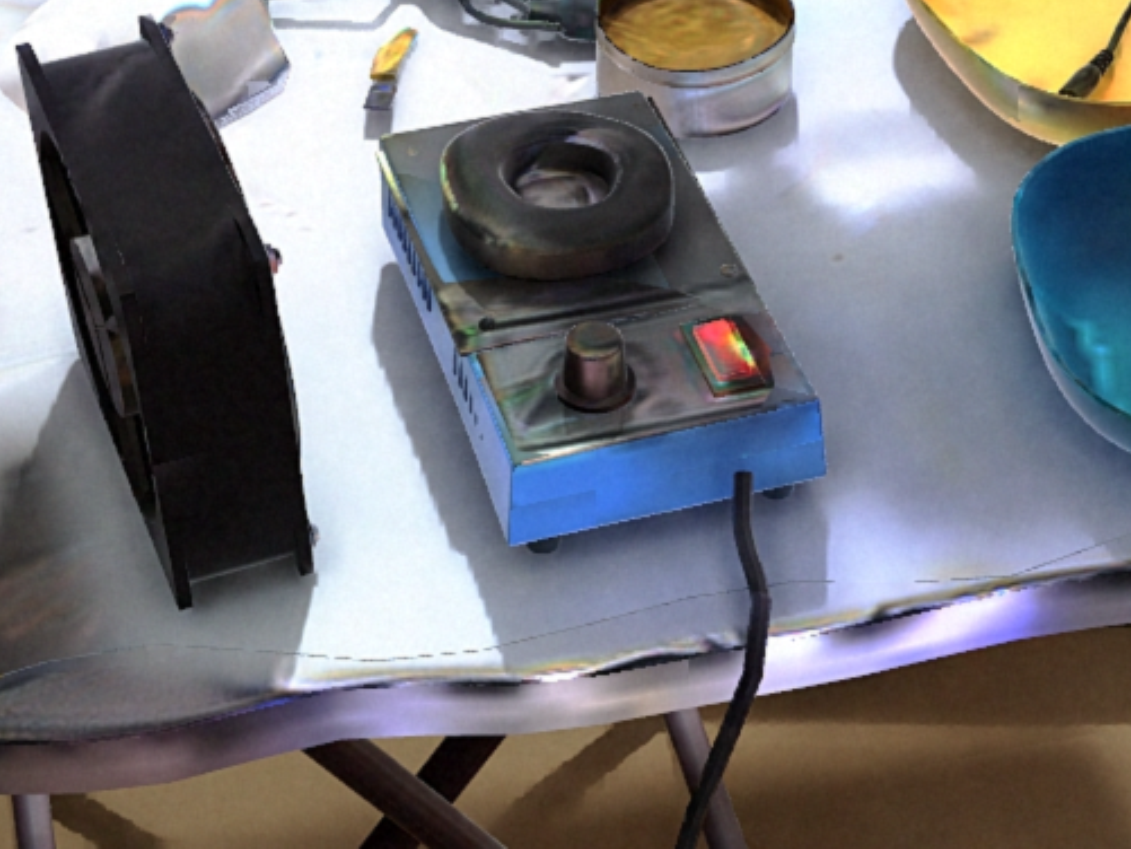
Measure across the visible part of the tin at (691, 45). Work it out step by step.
Real span ≈ 6.5 cm
Edges: (595, 45), (792, 45)
Span in pixels = 792 - 595 = 197 px
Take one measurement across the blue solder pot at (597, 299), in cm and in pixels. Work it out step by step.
Real span ≈ 9.3 cm
Edges: (443, 372), (740, 255)
Span in pixels = √((740 - 443)² + (372 - 255)²) = 319 px
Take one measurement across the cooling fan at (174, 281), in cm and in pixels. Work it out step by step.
Real span ≈ 14.8 cm
Edges: (119, 45), (241, 568)
Span in pixels = √((241 - 119)² + (568 - 45)²) = 537 px
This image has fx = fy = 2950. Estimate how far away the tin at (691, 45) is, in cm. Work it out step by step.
Depth = focal length × real span / span in pixels = 2950 × 6.5 / 197 = 97.3 cm
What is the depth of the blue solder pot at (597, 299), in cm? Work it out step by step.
Depth = focal length × real span / span in pixels = 2950 × 9.3 / 319 = 86.0 cm
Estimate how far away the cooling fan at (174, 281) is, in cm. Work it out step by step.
Depth = focal length × real span / span in pixels = 2950 × 14.8 / 537 = 81.3 cm
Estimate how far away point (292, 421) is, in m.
0.79
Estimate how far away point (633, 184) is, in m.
0.86
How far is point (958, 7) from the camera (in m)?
1.02
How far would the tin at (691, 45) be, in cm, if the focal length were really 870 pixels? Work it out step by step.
Depth = focal length × real span / span in pixels = 870 × 6.5 / 197 = 28.7 cm
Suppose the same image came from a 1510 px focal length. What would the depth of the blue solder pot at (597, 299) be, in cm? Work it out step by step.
Depth = focal length × real span / span in pixels = 1510 × 9.3 / 319 = 44.0 cm
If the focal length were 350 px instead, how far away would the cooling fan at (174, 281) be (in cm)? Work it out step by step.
Depth = focal length × real span / span in pixels = 350 × 14.8 / 537 = 9.6 cm
